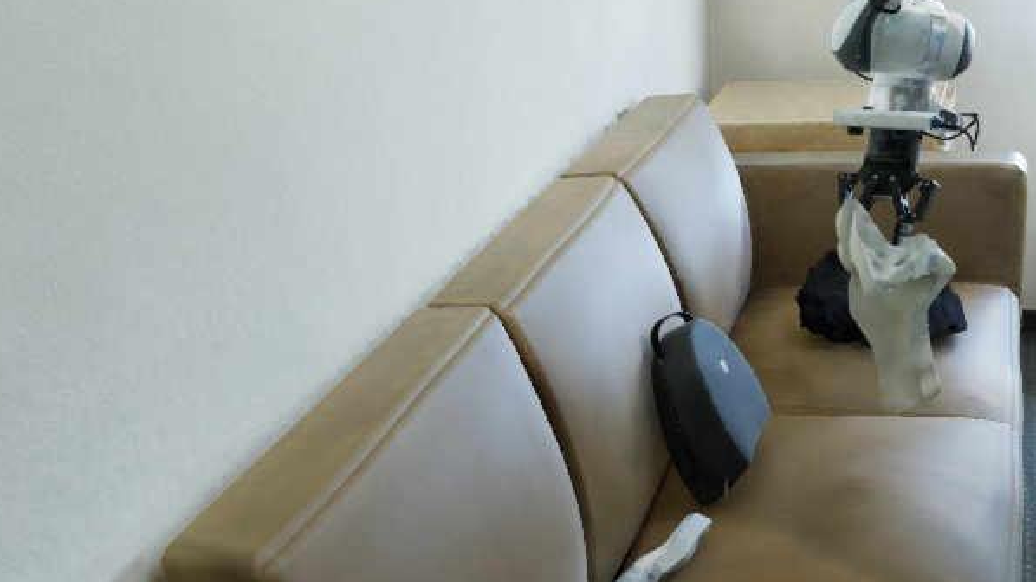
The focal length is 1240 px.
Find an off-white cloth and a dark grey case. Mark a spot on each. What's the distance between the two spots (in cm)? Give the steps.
Off-white cloth: at (900, 303), depth ~ 182.7 cm
Dark grey case: at (705, 399), depth ~ 183.7 cm
Difference in the image plane ~ 31.8 cm
Depth difference = 183.7 - 182.7 = 1.0 cm
Straight-line distance = sqrt(difference in the image plane**2 + depth difference**2) = sqrt(31.8**2 + 1.0**2) = 31.8 cm
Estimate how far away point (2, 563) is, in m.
1.001
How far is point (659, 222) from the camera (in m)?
2.140
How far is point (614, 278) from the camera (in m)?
1.896
